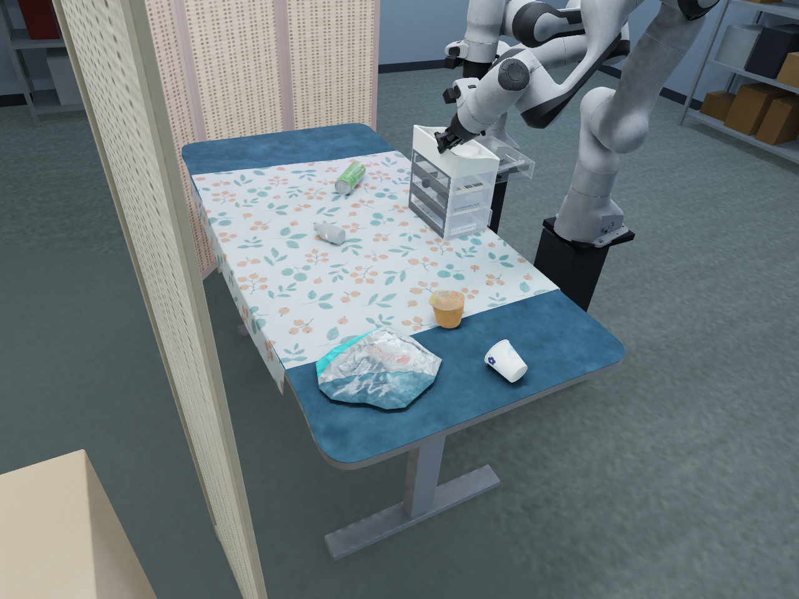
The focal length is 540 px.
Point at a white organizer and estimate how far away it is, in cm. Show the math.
Location: (451, 186)
Endpoints: (468, 235), (474, 140)
Apparent span = sqrt((474 - 468)**2 + (235 - 140)**2) = 95 px
Actual span ~ 26.8 cm
Distance from the camera = focal length * actual span / apparent span = 540 * 26.8 / 95 = 152.3 cm
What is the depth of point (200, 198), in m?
1.647
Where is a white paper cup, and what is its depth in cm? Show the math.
Location: (502, 360)
Endpoints: (492, 347), (521, 376)
Apparent span = sqrt((521 - 492)**2 + (376 - 347)**2) = 41 px
Actual span ~ 8.9 cm
Distance from the camera = focal length * actual span / apparent span = 540 * 8.9 / 41 = 117.2 cm
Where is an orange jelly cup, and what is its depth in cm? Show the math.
Location: (450, 301)
Endpoints: (446, 290), (446, 328)
Apparent span = 328 - 290 = 38 px
Actual span ~ 9.0 cm
Distance from the camera = focal length * actual span / apparent span = 540 * 9.0 / 38 = 127.9 cm
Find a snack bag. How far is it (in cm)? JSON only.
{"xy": [385, 373], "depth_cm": 107.4}
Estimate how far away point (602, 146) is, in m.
1.440
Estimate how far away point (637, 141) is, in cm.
129.6
